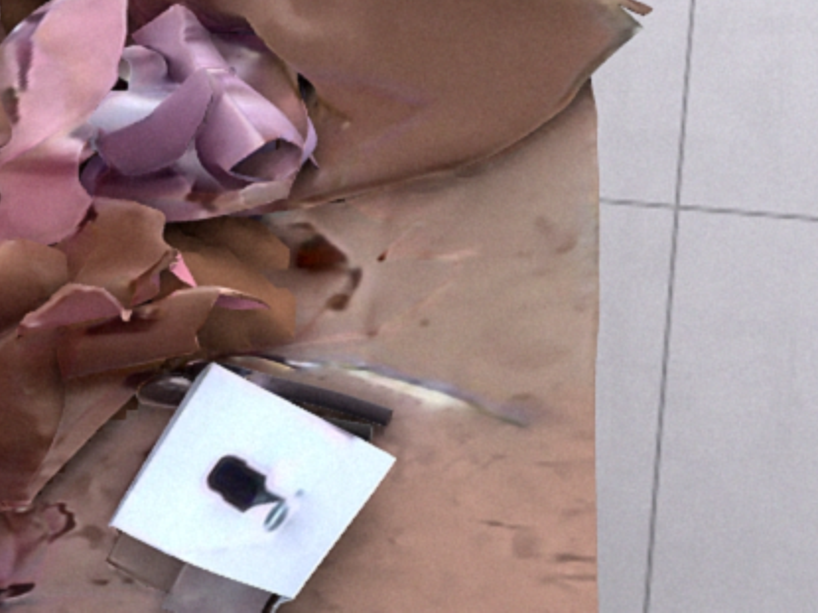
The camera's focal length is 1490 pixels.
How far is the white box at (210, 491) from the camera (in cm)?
89.3
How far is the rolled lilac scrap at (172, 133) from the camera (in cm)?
97.0
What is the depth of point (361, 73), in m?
0.99
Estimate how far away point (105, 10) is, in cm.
100.4
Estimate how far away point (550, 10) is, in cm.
100.4
